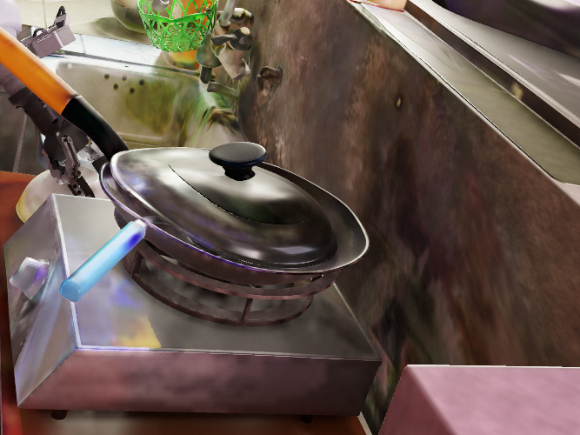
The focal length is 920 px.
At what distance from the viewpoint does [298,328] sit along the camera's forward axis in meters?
1.012

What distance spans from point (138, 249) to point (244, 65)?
73.3 centimetres

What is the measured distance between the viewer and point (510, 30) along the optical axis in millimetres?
1357

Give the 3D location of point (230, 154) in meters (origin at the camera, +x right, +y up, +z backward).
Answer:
(-0.063, 0.067, -0.979)

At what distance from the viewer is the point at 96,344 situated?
2.902 feet

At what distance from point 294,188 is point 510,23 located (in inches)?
19.73

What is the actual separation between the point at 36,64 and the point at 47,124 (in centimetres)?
20.4

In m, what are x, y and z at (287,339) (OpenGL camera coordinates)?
(-0.003, -0.129, -0.986)

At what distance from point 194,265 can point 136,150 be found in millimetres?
201

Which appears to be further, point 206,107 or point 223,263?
point 206,107

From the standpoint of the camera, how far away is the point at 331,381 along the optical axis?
39.31 inches

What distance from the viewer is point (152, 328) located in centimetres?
93.2

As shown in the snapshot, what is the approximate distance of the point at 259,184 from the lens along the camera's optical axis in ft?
3.298

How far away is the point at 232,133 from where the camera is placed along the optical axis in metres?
1.659

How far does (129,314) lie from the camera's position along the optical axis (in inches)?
37.07

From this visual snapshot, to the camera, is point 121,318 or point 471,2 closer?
point 121,318

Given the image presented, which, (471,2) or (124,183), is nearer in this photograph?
(124,183)
